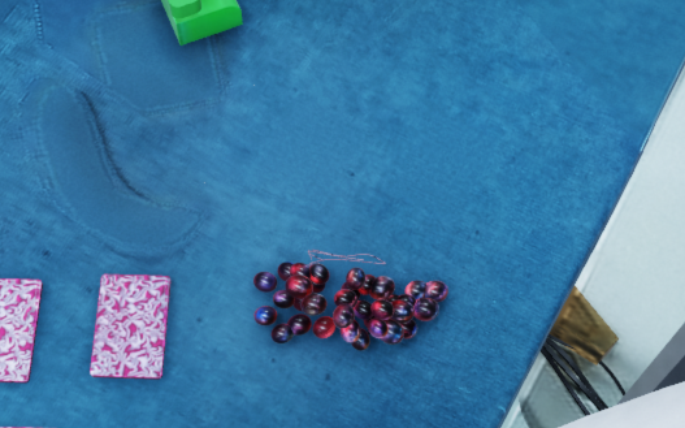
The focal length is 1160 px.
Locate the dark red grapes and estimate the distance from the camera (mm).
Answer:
[386, 325], 927 mm

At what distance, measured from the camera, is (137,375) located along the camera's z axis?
3.058ft

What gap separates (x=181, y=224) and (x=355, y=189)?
0.504 feet

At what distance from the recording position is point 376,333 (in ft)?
3.029

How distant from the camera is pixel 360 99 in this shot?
105.2cm

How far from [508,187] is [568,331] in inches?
28.23

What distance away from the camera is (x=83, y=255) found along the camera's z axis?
98.1 centimetres

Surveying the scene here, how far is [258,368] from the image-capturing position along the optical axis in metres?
0.942

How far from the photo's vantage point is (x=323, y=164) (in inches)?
40.27

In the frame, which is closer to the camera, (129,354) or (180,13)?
(129,354)

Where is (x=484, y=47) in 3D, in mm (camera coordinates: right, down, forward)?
(130, -153, 1078)

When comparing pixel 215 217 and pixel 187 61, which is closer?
pixel 215 217

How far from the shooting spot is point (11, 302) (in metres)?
0.956

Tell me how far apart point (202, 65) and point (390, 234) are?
23.9 cm

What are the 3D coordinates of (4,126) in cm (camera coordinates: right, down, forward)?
(-30.3, -7.8, 103.3)

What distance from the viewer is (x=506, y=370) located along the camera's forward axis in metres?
0.947

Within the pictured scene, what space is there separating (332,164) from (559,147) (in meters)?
0.201

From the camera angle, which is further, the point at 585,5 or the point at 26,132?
the point at 585,5
